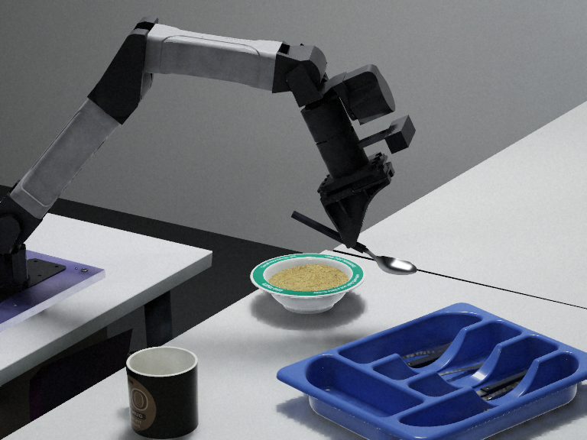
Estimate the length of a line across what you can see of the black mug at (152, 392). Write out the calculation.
True size: about 8.8 cm
Edge pixels: (128, 393), (197, 391)
Apparent size = sqrt((197 - 128)^2 + (393 - 391)^2) = 69 px
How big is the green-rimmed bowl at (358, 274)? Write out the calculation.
True size: about 15.5 cm
Edge pixels: (253, 283), (361, 283)
Apparent size = 361 - 253 = 108 px
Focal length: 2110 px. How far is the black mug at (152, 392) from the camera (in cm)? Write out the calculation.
Distance = focal length * true size / apparent size = 2110 * 8.8 / 69 = 269.1 cm
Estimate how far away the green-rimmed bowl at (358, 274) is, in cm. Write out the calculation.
Distance = focal length * true size / apparent size = 2110 * 15.5 / 108 = 302.8 cm
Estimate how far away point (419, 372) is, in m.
2.81
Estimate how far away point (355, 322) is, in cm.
300.1
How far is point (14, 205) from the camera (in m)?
2.98
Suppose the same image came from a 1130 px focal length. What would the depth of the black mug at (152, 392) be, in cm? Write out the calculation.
Distance = focal length * true size / apparent size = 1130 * 8.8 / 69 = 144.1 cm
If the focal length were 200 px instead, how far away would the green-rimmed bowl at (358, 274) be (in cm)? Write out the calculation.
Distance = focal length * true size / apparent size = 200 * 15.5 / 108 = 28.7 cm
